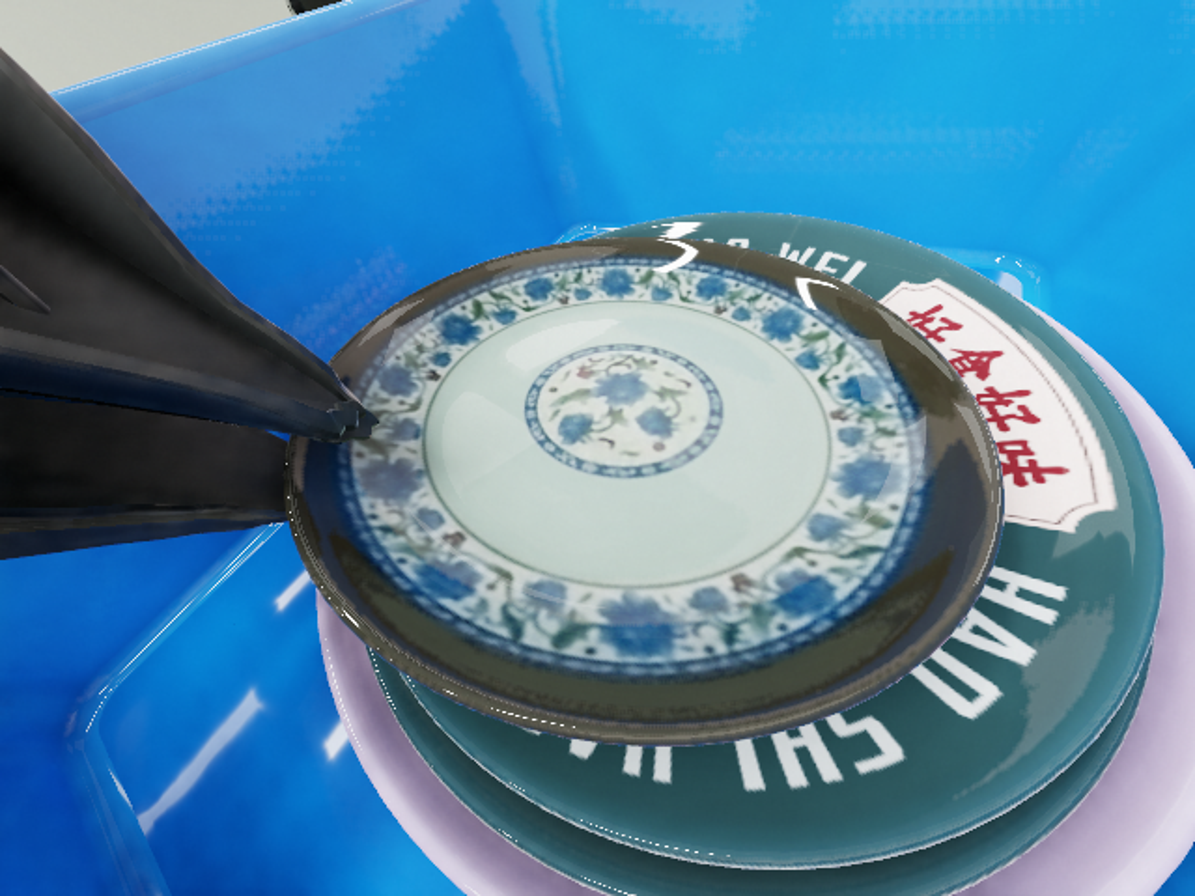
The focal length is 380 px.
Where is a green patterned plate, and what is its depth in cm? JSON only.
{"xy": [495, 555], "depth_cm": 7.4}
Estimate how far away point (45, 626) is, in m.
0.119
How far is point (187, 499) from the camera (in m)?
0.060
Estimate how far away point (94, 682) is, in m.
0.129
